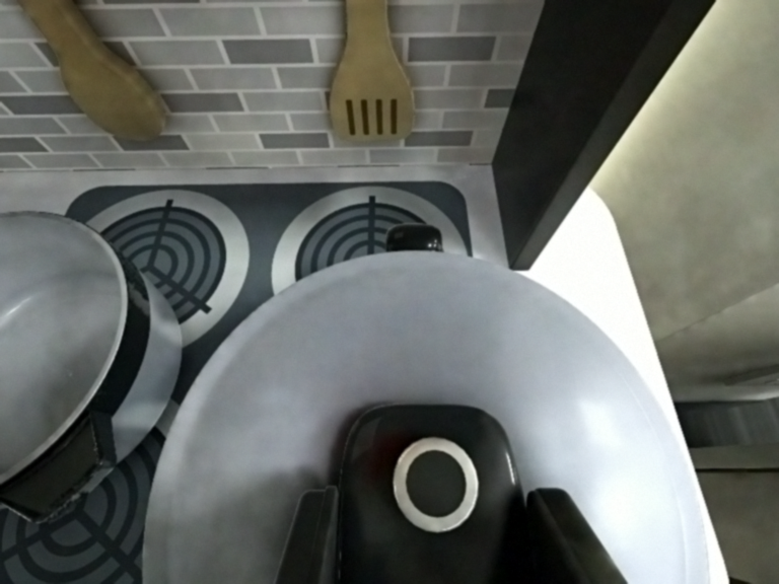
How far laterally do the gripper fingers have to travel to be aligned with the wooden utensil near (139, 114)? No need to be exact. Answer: 15 centimetres left
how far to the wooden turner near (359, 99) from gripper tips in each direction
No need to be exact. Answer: 2 centimetres left; 13 centimetres up; 15 centimetres forward
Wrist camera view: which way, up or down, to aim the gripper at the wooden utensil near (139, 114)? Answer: up
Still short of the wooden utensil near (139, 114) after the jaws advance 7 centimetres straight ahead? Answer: yes
